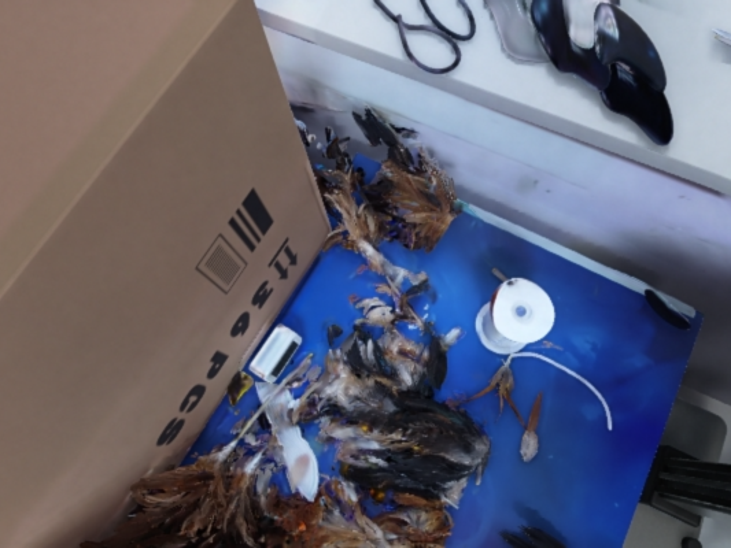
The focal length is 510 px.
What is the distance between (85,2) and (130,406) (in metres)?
0.41

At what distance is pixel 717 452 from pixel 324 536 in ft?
3.90

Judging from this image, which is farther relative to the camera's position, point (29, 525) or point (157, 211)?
point (29, 525)

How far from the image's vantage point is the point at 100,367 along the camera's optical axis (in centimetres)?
50.3

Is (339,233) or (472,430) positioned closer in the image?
(472,430)

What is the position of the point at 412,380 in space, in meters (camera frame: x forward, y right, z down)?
(0.835, 0.076, 0.173)

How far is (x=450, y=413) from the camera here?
2.655 ft

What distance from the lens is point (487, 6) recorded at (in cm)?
79.6

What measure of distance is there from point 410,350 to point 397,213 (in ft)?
0.78

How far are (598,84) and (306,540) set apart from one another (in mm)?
771

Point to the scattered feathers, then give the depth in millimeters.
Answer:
(343, 378), 831 millimeters

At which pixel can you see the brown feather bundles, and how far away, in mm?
(410, 196), 895 mm

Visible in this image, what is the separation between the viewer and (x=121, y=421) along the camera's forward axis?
587 mm

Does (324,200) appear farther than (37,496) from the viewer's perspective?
Yes

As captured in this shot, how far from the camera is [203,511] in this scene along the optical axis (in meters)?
0.72

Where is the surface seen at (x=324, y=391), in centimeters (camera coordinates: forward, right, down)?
(82.6, -6.6, 18.9)

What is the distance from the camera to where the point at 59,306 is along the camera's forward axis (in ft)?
1.36

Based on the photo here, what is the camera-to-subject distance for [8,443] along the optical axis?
437 millimetres

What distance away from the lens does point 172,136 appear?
1.430 feet
